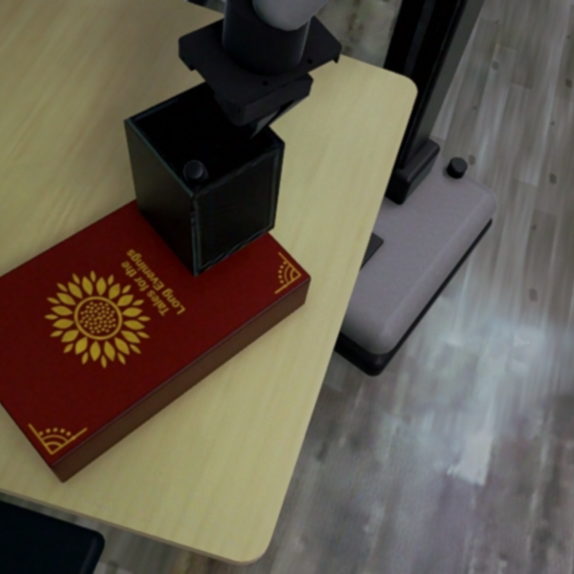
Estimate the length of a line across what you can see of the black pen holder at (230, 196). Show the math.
Actual span ≈ 14.8 cm
Edges: (164, 100), (251, 242)
Span in the image = sqrt((251 - 164)^2 + (242 - 100)^2) = 167 px
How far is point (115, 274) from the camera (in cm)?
64.6
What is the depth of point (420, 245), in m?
1.42
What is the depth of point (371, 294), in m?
1.35
